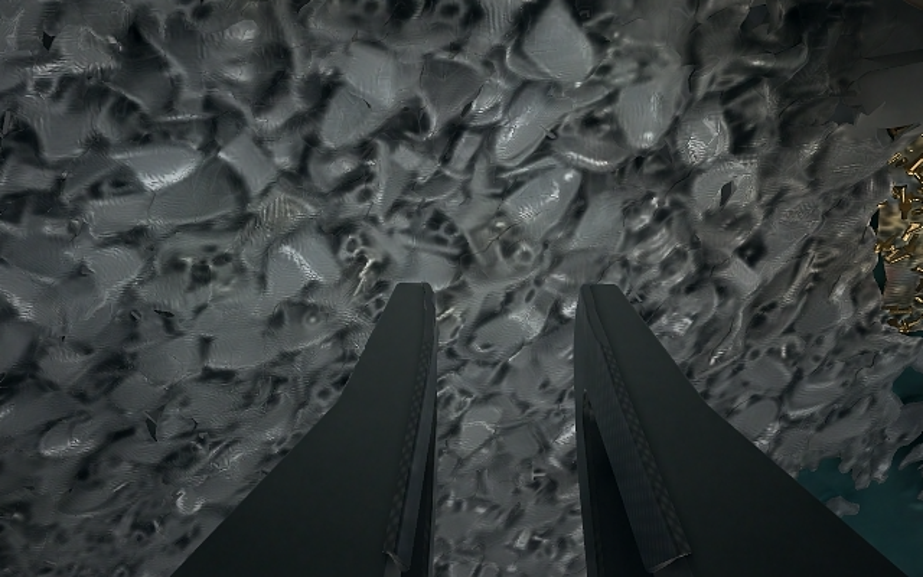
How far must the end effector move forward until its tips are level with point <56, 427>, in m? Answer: Something like 0.198 metres.
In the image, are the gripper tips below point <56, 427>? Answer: No.
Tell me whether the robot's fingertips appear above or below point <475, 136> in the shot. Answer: In the shot, the robot's fingertips are below point <475, 136>.
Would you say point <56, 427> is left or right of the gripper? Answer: Going by the photo, left.
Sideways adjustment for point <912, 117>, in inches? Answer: Roughly 5.3 inches to the right for point <912, 117>.
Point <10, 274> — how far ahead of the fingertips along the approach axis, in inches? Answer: About 7.0 inches, forward only.
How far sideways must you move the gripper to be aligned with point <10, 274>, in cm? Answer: I'd say 16.8 centimetres to the left.
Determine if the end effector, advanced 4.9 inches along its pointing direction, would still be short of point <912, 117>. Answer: Yes
